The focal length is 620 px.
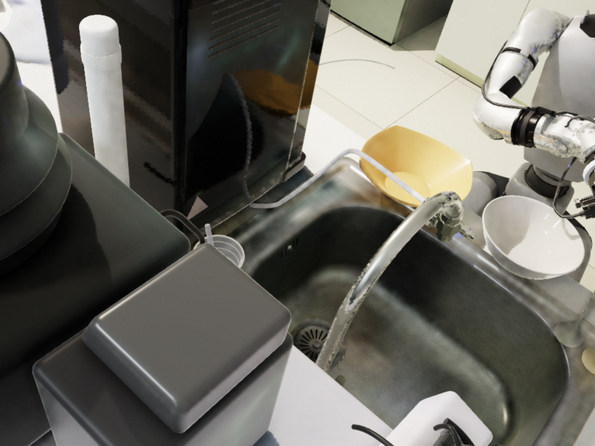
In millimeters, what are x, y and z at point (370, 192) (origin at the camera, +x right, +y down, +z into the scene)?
(129, -54, 1090)

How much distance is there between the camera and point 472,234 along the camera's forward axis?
69.3 centimetres

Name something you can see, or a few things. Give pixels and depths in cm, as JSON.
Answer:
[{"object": "black box", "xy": [220, 375], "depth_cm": 33.7}, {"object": "white bowl", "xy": [520, 229], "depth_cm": 105.3}]

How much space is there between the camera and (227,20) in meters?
0.70

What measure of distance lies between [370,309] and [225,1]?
66.9 centimetres

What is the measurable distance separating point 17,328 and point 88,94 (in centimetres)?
36.3

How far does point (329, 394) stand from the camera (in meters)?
0.54

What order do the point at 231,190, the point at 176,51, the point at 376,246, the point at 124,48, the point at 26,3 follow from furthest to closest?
the point at 26,3 → the point at 376,246 → the point at 231,190 → the point at 124,48 → the point at 176,51

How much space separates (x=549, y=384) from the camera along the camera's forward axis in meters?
0.95

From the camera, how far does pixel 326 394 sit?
0.54m

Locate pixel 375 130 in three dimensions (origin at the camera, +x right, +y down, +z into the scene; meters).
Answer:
(0.324, -0.379, 2.548)

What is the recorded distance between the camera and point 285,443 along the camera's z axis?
503 mm

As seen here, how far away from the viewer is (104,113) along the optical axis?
702 millimetres

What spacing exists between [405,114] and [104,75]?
2123mm

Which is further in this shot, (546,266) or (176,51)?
(546,266)

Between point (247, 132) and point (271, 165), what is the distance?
12.4cm

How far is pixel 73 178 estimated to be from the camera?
0.49 meters

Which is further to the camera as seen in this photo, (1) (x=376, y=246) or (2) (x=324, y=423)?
(1) (x=376, y=246)
